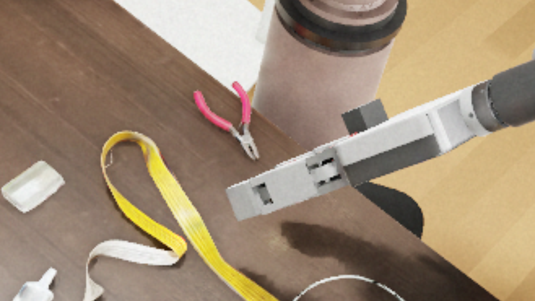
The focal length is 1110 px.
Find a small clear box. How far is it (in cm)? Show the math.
Position in the image: (26, 187)
Edges: (11, 202), (55, 170)
Size in the image = sqrt((55 - 11)^2 + (202 - 170)^2) = 54 px
Actual size: about 5.7 cm
Distance = focal length * actual size / size in the image = 1110 * 5.7 / 54 = 117.2 cm
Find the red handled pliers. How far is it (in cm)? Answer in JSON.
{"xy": [246, 116], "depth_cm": 132.2}
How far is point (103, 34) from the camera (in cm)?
136.0
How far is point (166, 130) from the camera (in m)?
1.29
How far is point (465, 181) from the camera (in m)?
2.39
